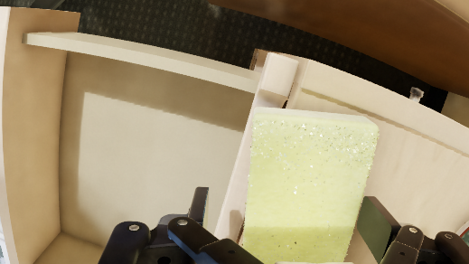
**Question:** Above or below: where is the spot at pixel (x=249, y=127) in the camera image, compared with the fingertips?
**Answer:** above

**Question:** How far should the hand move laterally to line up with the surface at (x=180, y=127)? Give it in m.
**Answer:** left by 0.10

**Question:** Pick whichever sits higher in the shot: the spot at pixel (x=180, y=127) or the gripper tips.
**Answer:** the spot at pixel (x=180, y=127)

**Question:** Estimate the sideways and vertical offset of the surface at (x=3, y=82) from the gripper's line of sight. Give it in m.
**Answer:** left by 0.26; up by 0.08

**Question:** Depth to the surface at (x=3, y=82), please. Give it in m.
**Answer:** 0.23

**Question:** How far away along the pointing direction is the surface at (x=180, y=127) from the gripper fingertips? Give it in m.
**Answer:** 0.20

